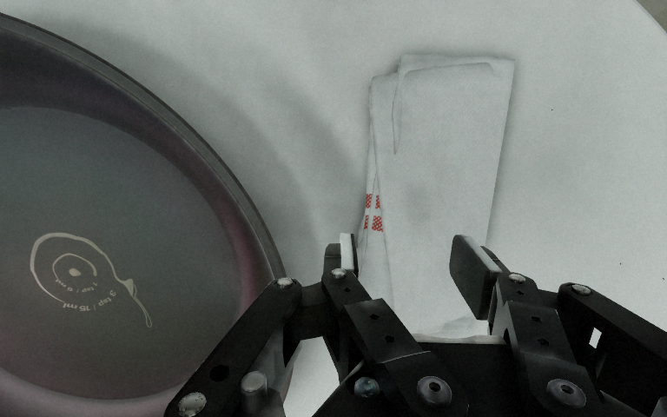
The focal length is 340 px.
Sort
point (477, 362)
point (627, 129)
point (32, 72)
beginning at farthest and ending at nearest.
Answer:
point (627, 129) > point (32, 72) > point (477, 362)

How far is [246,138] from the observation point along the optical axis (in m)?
0.21

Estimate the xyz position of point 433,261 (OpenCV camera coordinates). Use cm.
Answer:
(6.3, 3.3, 21.8)

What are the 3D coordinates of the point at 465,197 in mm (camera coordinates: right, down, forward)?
(80, -7, 209)

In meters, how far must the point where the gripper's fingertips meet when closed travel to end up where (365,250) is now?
0.06

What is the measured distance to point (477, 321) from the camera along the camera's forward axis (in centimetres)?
25.0

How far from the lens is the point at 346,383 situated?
81mm

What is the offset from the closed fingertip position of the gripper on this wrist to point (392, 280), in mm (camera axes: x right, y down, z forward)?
(6, 26, 56)

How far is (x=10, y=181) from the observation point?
0.697 feet

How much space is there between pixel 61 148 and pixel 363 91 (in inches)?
7.18

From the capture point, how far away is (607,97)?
19.8cm

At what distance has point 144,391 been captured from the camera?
269mm

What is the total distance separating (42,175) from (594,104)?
331 millimetres

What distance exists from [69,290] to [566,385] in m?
0.29

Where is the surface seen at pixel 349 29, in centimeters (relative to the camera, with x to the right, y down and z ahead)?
(0.9, -9.7, 18.7)

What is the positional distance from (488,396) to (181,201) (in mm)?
196

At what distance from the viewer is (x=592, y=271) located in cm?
23.6

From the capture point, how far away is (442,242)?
215 mm

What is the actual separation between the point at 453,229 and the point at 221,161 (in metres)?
0.14

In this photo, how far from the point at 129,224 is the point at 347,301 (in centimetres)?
17.9

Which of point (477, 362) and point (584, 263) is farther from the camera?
point (584, 263)

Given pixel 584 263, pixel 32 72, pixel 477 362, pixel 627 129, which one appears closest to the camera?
pixel 477 362

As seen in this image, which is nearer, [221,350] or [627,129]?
[221,350]

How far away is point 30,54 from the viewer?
6.34 inches

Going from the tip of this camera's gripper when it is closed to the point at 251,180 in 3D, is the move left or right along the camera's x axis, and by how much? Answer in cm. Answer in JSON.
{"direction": "left", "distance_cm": 8.4}

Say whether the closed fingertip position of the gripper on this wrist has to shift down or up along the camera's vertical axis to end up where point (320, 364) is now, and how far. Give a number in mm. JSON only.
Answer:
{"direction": "down", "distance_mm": 99}

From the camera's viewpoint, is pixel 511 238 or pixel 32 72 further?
pixel 511 238
